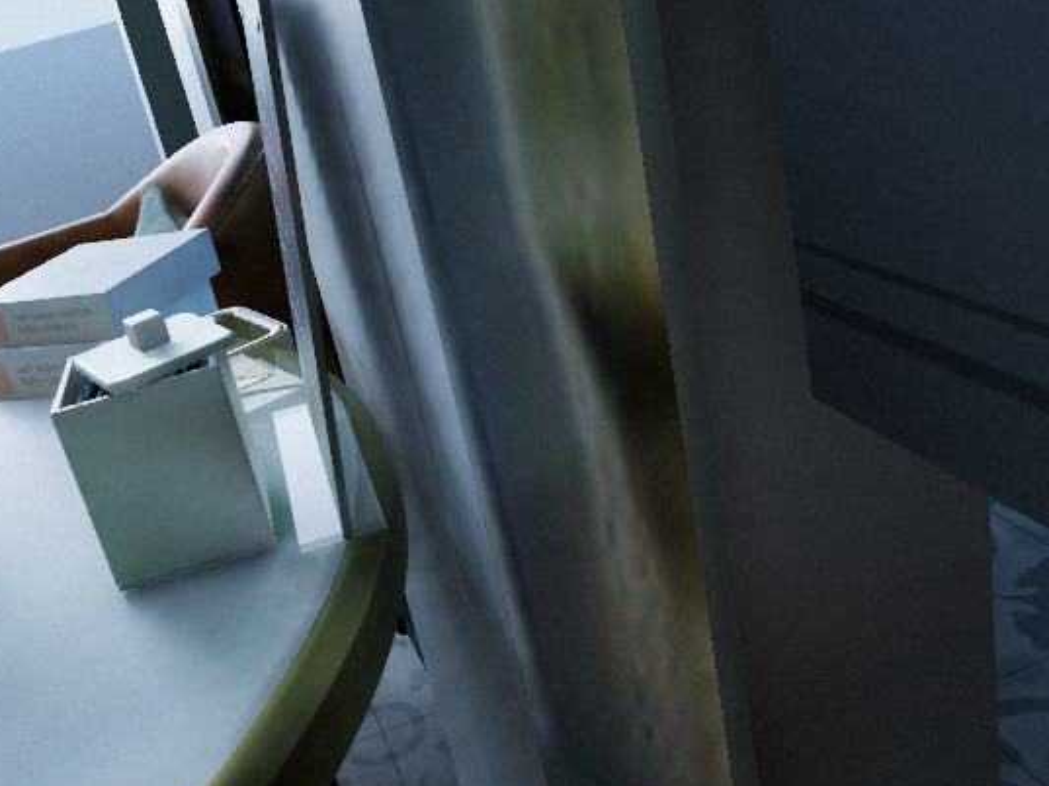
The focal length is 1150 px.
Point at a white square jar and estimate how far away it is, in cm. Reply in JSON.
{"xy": [192, 446], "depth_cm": 46.1}
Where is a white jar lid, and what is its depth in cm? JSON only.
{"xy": [157, 358], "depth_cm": 46.2}
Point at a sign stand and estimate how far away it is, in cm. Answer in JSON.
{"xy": [313, 442], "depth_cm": 56.1}
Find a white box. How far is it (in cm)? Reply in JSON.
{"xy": [127, 268], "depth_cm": 73.1}
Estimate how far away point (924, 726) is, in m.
0.484
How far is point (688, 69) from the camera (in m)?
0.360
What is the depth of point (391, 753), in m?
1.439
